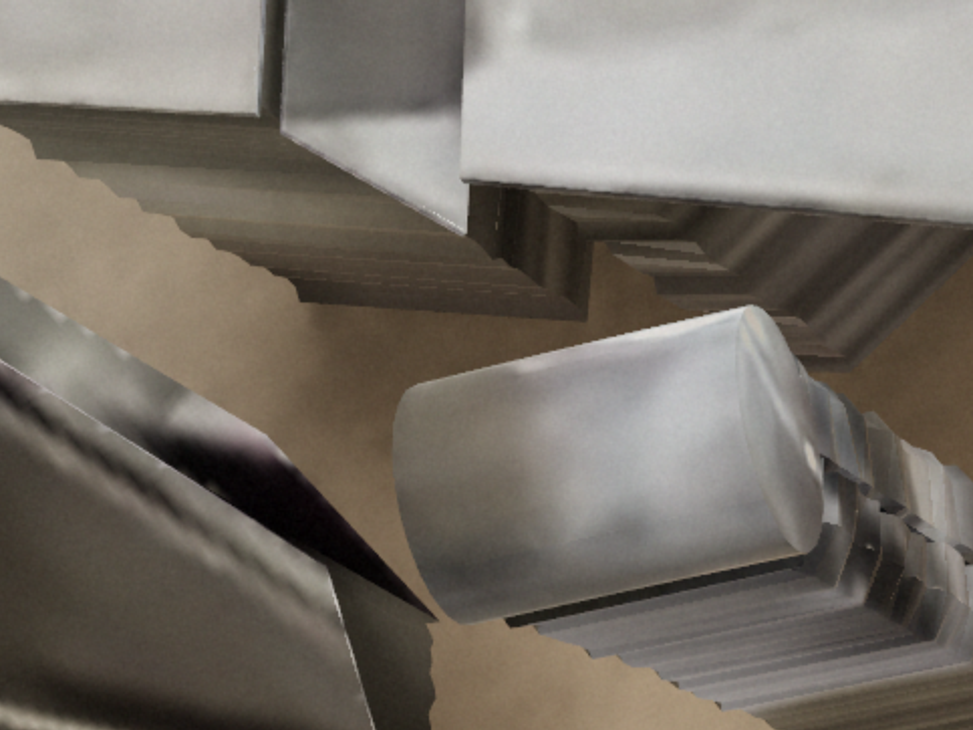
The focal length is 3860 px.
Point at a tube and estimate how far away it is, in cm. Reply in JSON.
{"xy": [494, 444], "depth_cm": 44.7}
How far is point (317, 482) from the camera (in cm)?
65.2
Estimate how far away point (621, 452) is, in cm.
44.2
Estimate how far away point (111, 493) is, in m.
0.553
